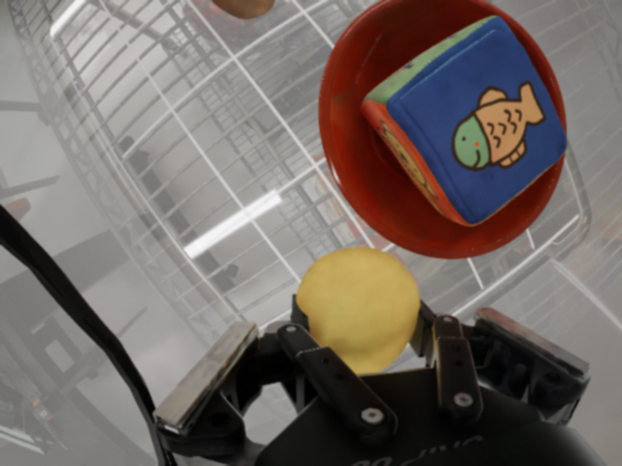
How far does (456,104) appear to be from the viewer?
113 mm

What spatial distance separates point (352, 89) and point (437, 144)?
0.254 feet

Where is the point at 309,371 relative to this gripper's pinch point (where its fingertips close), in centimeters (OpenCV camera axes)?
(-2.3, 0.2, -8.1)

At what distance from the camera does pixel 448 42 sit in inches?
4.38

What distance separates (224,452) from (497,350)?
11.7 cm

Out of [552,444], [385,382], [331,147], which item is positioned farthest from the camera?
[331,147]

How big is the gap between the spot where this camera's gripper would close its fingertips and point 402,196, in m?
0.081

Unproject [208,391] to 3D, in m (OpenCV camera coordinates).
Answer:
(-0.029, 0.045, 0.077)

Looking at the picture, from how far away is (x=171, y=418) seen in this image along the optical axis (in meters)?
0.061

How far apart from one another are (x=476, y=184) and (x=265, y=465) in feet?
0.433

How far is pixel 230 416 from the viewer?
6.9 cm

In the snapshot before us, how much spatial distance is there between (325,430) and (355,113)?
0.566 feet

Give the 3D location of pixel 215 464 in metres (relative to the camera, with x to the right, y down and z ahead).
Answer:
(-0.025, 0.060, 0.063)

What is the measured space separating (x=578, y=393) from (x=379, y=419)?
0.072 meters

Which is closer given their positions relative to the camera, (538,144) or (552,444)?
(552,444)

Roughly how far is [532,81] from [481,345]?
119mm

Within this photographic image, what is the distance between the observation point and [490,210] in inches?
5.10

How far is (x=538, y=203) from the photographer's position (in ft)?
0.523

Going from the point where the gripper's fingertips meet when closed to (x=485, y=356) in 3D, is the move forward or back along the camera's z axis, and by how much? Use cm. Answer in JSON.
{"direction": "back", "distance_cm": 5.6}

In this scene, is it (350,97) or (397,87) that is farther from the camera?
(350,97)

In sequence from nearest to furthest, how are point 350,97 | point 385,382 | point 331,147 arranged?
point 385,382, point 331,147, point 350,97

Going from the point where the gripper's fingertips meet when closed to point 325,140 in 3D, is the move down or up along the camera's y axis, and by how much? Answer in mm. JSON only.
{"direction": "up", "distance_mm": 87}

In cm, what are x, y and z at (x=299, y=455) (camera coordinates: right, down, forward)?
(-0.3, 5.3, 6.1)

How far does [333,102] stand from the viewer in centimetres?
15.5

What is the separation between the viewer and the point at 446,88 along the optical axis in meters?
0.111

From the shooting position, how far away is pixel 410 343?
14.5 cm

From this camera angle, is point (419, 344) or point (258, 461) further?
point (419, 344)
